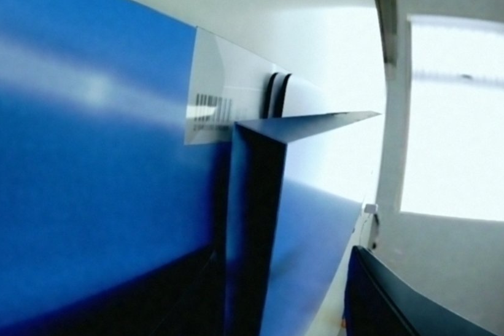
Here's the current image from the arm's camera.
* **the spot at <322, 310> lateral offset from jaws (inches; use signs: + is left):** -3
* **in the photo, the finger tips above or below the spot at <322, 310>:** above
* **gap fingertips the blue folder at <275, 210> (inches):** 1
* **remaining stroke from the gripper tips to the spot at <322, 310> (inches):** 9
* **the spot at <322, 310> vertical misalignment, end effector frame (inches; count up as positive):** -15
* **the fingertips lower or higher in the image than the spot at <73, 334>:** higher
